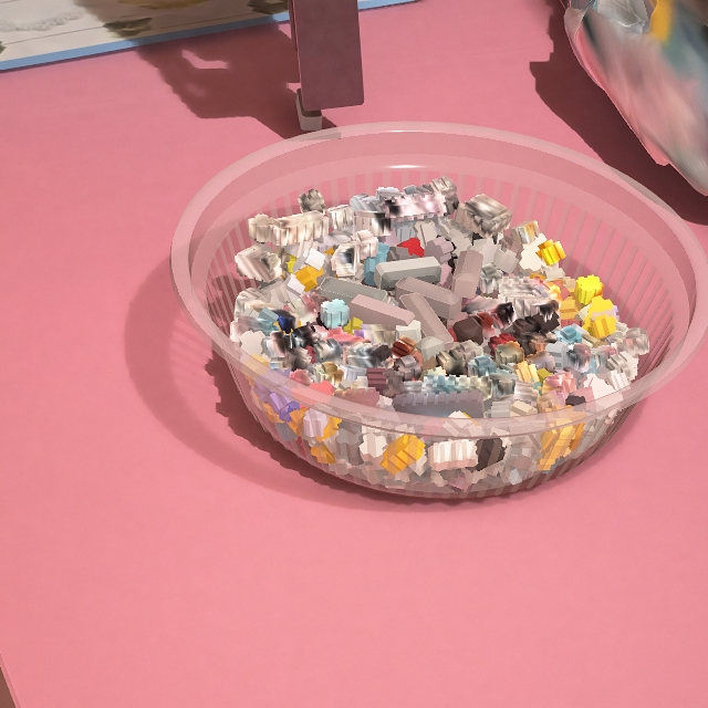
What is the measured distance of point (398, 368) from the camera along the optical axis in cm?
75.5

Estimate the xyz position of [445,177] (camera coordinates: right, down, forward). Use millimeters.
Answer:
(29, -55, 819)

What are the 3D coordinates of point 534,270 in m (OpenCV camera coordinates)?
(0.056, -0.026, 0.811)

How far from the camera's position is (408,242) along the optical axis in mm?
810

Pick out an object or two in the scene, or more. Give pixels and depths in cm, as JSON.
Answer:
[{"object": "small brick", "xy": [441, 300], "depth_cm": 78.3}]

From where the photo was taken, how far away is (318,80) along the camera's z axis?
0.878m

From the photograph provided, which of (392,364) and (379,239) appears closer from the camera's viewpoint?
(392,364)

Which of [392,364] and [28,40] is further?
[28,40]

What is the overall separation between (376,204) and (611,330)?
8.5 cm

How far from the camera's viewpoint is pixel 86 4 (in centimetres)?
96.9

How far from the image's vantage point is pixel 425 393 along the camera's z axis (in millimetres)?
748

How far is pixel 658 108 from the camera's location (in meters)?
0.872

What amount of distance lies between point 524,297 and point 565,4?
22.7 cm

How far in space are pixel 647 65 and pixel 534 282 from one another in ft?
0.384

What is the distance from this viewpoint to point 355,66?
0.876 meters

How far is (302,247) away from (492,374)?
0.265ft

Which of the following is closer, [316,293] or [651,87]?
[316,293]

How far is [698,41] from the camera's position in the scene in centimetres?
87.1
